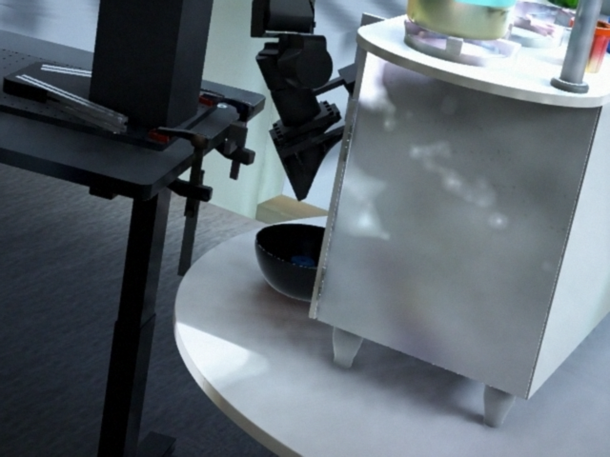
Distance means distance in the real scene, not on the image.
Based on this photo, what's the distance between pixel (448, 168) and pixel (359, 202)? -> About 13cm
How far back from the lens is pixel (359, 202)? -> About 165cm
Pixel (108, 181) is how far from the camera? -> About 201cm
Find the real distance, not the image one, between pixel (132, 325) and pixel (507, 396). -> About 91cm
